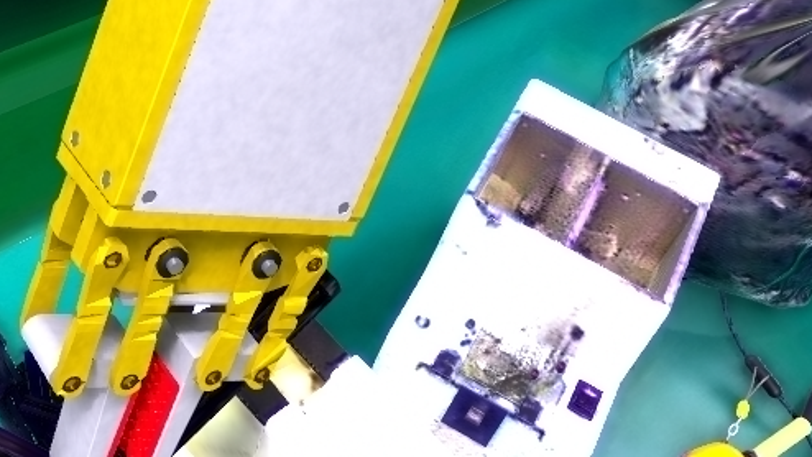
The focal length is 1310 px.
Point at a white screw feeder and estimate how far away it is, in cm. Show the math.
Position in the image: (569, 268)
Opposite edges: (442, 238), (645, 346)
Span in pixels = √((645 - 442)² + (346 - 238)²) = 230 px
Real span ≈ 12.0 cm
Distance from the camera = focal length × real span / span in pixels = 1310 × 12.0 / 230 = 68.3 cm
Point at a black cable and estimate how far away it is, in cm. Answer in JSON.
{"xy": [809, 411], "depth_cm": 80.3}
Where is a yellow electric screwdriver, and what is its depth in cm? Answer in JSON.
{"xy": [742, 413], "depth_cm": 78.7}
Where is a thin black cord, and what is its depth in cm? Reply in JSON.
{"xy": [761, 370], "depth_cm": 83.9}
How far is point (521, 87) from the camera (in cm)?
98.1
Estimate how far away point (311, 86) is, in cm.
38.1
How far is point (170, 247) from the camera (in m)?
0.387
